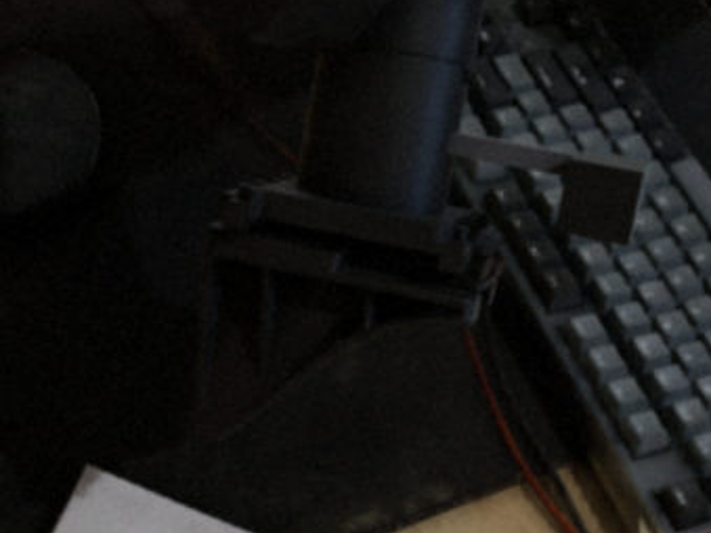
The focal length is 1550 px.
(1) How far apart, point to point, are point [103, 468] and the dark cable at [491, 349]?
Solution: 19.7 cm
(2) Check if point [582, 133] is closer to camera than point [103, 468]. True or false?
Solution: False
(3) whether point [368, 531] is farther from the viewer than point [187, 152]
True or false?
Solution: False
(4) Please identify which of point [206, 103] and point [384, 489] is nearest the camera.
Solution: Point [384, 489]
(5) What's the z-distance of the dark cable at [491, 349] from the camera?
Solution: 76.1 cm
